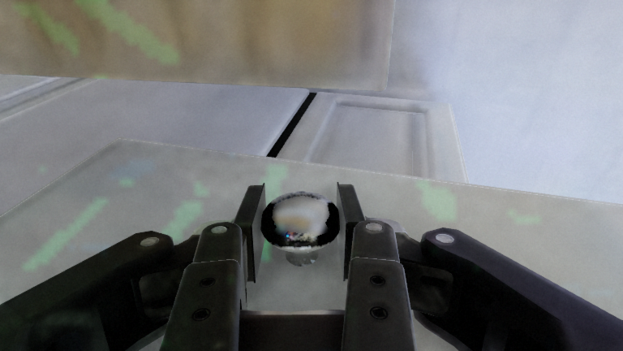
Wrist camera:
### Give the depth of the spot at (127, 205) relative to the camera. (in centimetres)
16.4 centimetres

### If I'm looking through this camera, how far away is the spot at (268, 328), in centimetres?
6.3 centimetres

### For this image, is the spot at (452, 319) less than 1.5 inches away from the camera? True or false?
False

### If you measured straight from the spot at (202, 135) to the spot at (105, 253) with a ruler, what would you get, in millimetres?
546 millimetres

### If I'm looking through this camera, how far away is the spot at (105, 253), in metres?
0.083 metres

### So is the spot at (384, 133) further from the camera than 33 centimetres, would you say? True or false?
True

